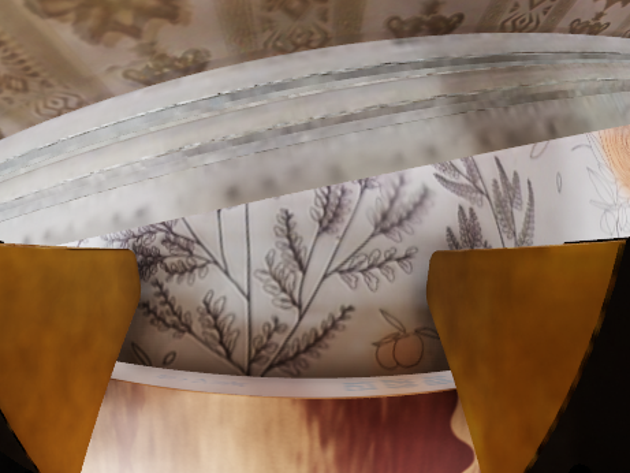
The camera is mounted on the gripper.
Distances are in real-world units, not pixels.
Operator: Please give distance of the spot at pixel (x=499, y=10) from the spot at pixel (x=524, y=226).
Robot: 14.2 cm
Operator: Give the 3D distance separating the spot at pixel (x=305, y=403) and the spot at pixel (x=518, y=208).
Robot: 8.5 cm
Operator: Depth of the spot at pixel (x=596, y=100) from the viewer?
Robot: 13.3 cm
Operator: Between the spot at pixel (x=347, y=362) and the spot at pixel (x=287, y=376), how far is it?
Robot: 1.6 cm
Operator: Depth reading at the spot at pixel (x=524, y=226)?
Robot: 10.1 cm
